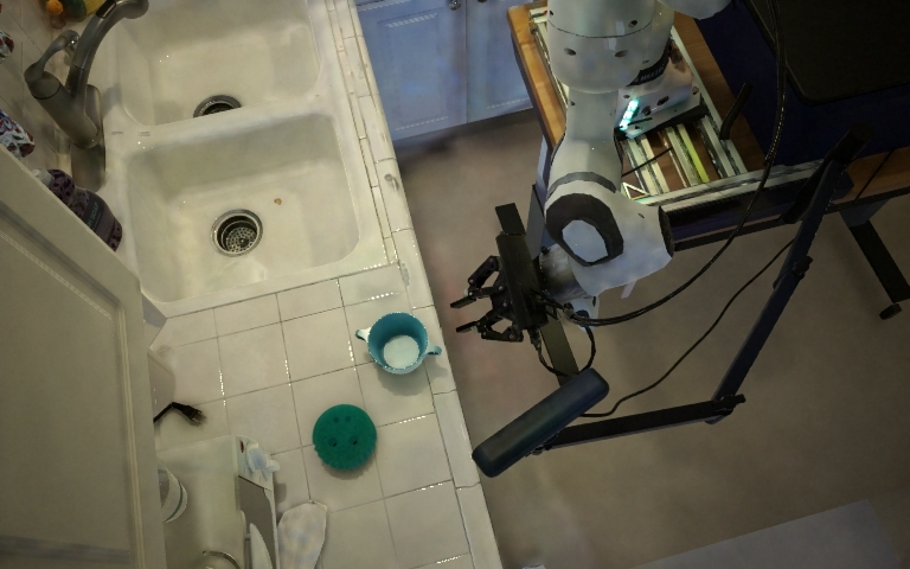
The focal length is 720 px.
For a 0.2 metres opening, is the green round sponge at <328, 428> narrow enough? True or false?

true

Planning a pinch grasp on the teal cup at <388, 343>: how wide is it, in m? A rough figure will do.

about 0.1 metres

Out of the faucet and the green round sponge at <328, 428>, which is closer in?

the green round sponge

